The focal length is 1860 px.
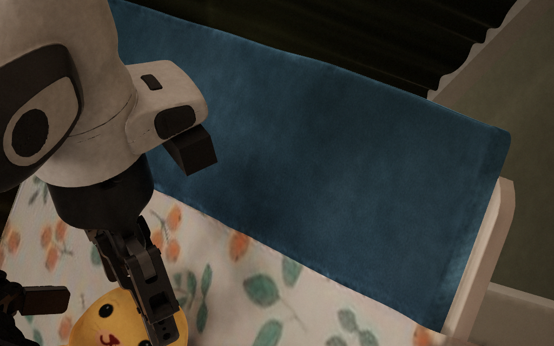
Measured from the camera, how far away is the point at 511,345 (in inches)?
66.53

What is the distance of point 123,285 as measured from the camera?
1364 millimetres

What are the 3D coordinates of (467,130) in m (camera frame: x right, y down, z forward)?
(0.132, -0.029, 1.284)

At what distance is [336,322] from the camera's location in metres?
1.339

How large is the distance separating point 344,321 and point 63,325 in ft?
1.209

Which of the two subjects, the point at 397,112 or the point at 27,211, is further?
the point at 27,211

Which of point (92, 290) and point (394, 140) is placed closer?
point (394, 140)

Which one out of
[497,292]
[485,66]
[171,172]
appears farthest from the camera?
[485,66]

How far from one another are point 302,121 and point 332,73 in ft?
0.149

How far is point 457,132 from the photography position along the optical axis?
1.291m

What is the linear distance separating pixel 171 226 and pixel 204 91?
116 mm

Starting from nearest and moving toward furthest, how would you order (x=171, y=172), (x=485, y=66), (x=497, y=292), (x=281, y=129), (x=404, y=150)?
(x=404, y=150) < (x=281, y=129) < (x=171, y=172) < (x=497, y=292) < (x=485, y=66)

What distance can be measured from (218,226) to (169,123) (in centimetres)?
18.0

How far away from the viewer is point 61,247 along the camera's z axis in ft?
5.403

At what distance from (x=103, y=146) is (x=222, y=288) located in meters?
0.214

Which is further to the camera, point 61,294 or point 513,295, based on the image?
point 513,295

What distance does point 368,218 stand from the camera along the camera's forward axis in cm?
134.2

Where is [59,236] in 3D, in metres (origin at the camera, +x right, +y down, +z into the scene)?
(-0.194, 0.057, 1.654)

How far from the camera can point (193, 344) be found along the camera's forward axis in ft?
4.808

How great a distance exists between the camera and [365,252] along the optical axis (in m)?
1.336

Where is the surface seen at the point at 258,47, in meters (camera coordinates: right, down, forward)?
(-0.015, -0.101, 1.496)

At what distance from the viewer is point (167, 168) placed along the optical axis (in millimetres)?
1553

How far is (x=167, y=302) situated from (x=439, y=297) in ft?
0.684
